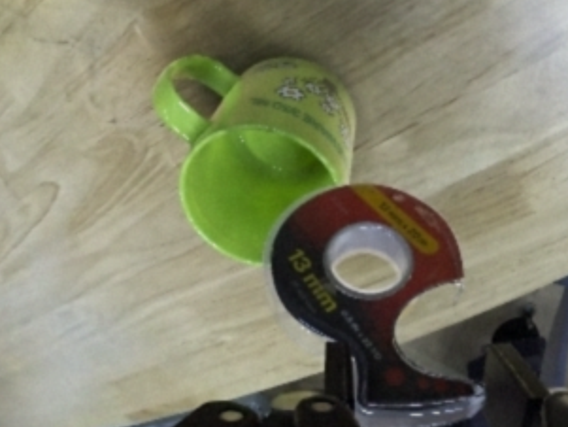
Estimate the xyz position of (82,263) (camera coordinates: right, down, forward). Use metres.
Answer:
(-0.174, 0.045, 0.470)

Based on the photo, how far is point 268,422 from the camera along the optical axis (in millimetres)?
119

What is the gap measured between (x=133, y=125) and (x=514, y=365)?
0.310 metres

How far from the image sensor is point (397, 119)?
13.62 inches

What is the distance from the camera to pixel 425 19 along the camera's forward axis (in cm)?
30.6

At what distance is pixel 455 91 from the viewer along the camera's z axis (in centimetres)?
32.8

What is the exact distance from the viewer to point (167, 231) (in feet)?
1.413

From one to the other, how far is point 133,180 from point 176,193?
0.034 metres

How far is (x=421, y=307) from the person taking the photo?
43.3 centimetres

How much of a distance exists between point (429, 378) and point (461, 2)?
8.87 inches

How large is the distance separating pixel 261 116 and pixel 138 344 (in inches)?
13.09

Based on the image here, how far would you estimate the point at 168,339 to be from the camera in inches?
19.92

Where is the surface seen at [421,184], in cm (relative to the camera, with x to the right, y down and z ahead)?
(9.1, -1.9, 37.0)

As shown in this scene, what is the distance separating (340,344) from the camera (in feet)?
0.509
